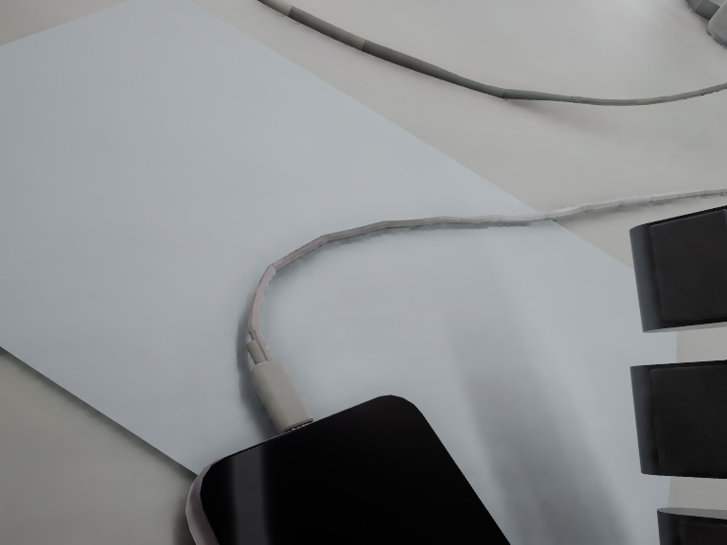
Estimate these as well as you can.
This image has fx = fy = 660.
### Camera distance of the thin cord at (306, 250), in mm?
~234 millimeters

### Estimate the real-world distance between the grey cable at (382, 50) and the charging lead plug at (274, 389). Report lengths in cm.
~24.7 centimeters

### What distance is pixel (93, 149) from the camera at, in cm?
~23.7 centimeters

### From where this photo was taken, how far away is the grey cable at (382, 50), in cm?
~37.0 centimeters

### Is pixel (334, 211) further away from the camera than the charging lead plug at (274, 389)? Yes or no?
yes

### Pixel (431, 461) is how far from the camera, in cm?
~18.0 centimeters

